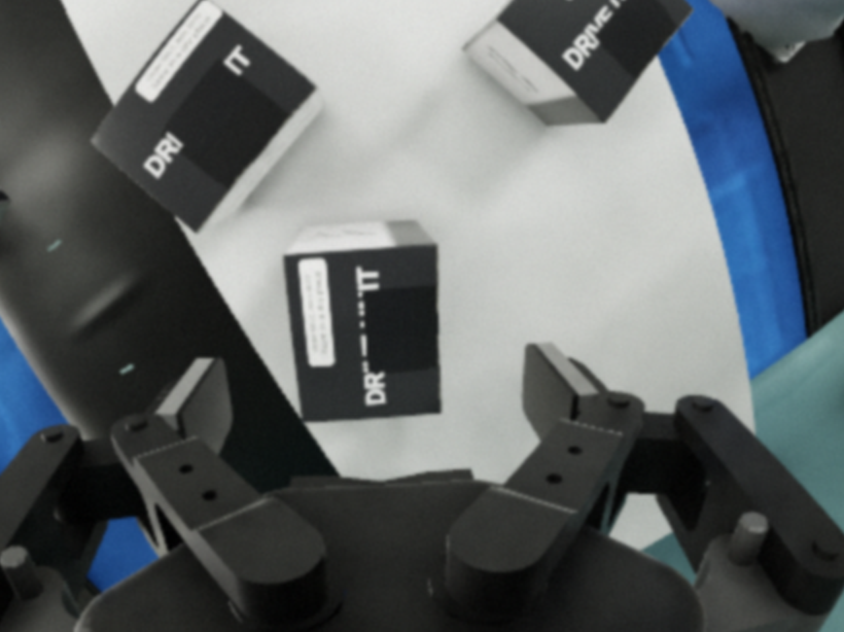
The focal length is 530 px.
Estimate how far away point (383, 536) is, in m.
0.070
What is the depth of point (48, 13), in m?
0.266
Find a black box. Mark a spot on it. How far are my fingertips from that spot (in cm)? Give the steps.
Where the fingertips would meet: pixel (375, 375), depth ≈ 15.2 cm
Black box: pixel (375, 274), depth ≈ 15.8 cm
Forward = object depth - fingertip depth = 15.8 - 15.2 = 0.6 cm
Right of the fingertips ≈ 0.0 cm
Down from the fingertips ≈ -2.9 cm
Straight-line distance = sqrt(forward^2 + right^2 + down^2) = sqrt(0.6^2 + 0.0^2 + (-2.9)^2) = 3.0 cm
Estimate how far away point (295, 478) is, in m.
0.086
